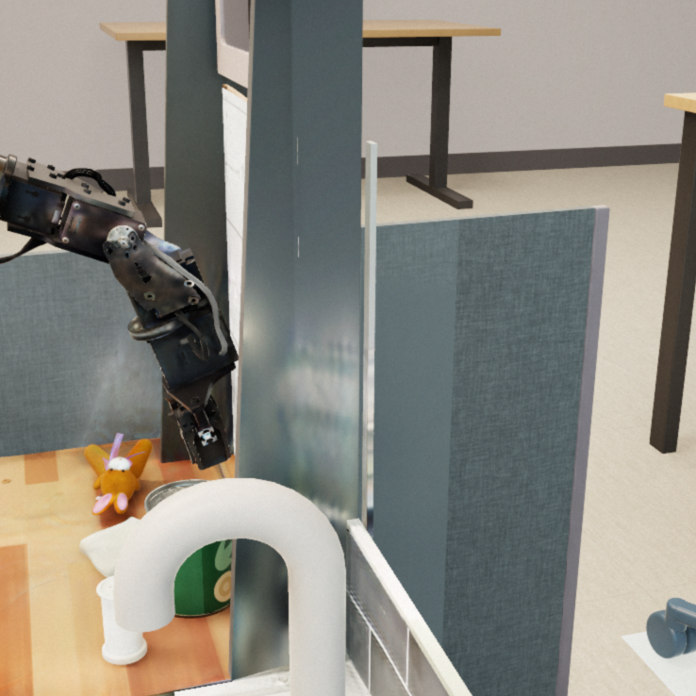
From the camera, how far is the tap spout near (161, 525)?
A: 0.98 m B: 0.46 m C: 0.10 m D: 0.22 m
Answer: B
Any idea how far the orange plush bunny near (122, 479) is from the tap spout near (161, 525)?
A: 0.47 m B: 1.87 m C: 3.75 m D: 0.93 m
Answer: A
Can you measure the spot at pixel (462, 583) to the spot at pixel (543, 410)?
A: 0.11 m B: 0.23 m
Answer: B
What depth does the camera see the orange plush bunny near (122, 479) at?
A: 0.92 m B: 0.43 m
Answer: A
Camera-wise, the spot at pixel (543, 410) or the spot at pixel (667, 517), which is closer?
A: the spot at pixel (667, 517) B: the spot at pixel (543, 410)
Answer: B
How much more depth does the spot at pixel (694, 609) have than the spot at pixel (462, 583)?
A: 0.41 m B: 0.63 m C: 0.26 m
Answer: C
